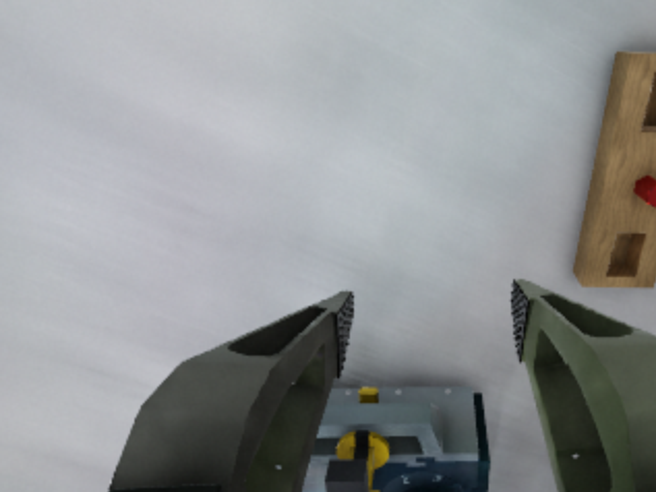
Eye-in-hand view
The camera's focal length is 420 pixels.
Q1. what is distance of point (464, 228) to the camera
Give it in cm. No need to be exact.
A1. 34 centimetres

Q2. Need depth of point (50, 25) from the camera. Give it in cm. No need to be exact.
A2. 35 centimetres

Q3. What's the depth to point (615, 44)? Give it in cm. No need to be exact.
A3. 25 centimetres

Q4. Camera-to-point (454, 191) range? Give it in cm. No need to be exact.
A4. 33 centimetres

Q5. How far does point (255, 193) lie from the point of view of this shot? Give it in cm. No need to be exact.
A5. 38 centimetres

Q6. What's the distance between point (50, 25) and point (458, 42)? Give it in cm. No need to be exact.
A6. 29 centimetres

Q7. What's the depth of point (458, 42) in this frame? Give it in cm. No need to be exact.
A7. 28 centimetres

